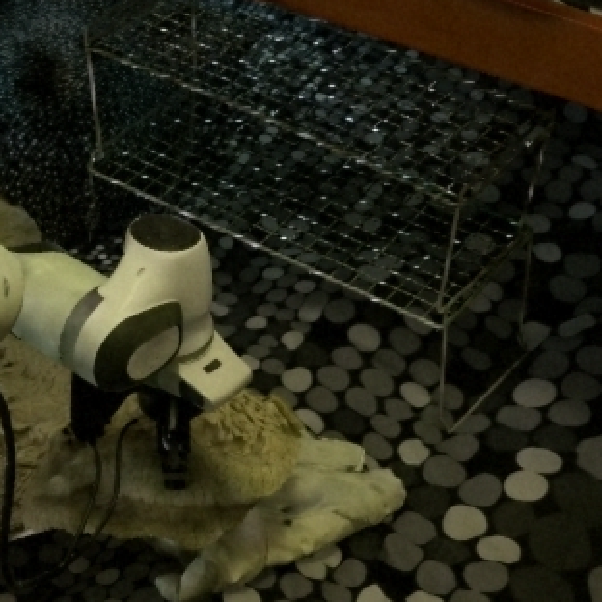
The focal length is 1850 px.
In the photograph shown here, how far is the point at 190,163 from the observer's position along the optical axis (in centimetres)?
274.8

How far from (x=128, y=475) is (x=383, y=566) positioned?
361mm

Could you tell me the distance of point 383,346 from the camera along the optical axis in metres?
2.480

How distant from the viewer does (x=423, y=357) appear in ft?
8.127

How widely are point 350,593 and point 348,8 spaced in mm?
691

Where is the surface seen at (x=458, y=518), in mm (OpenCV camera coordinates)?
(194, 267, 2265)

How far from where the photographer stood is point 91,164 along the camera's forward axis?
252.0 cm

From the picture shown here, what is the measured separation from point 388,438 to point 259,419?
1.057 feet

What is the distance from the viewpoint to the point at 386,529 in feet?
7.365

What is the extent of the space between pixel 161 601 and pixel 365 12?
0.710 meters

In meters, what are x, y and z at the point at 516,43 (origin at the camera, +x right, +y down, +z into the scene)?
(0.210, -0.251, 1.824)

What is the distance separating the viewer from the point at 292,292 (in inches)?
100.31

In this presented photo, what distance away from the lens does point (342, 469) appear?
225.9 centimetres

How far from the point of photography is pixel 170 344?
1783mm
